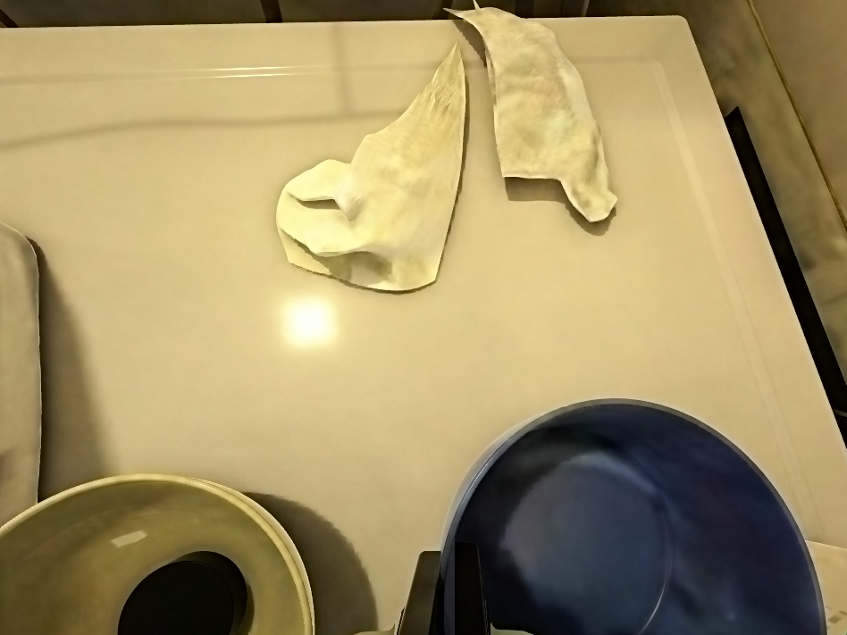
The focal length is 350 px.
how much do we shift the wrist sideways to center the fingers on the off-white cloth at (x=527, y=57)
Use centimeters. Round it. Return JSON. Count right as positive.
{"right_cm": 5}
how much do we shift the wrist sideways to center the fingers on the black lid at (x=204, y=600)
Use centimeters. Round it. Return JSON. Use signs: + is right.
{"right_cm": -12}
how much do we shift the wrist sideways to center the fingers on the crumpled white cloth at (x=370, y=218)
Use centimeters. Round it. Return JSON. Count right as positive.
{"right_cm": -5}
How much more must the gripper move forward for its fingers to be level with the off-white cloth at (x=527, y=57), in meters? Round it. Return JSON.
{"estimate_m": 0.16}
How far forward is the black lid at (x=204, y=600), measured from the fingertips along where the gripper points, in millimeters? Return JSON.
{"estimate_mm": 55}
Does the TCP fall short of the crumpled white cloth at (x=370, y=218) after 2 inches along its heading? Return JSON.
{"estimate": true}
